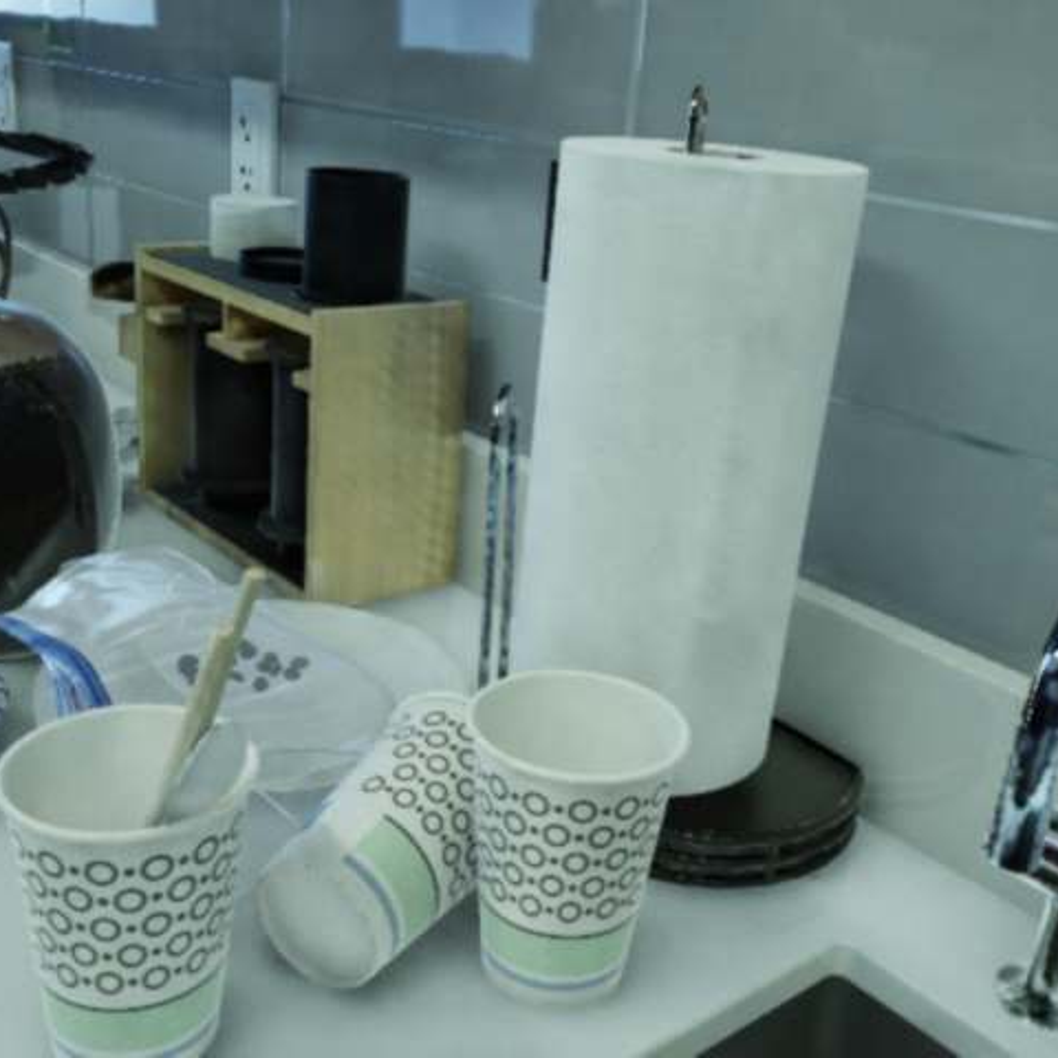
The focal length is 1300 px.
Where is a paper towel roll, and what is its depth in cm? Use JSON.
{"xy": [708, 386], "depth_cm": 53.7}
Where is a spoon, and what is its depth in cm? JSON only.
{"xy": [201, 787], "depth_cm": 42.4}
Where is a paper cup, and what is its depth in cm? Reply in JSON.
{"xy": [554, 838], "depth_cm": 48.8}
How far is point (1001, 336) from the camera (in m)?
0.600
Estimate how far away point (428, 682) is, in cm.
76.1
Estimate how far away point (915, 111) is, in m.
0.615
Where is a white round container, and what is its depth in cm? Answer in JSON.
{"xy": [234, 212], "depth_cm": 94.8}
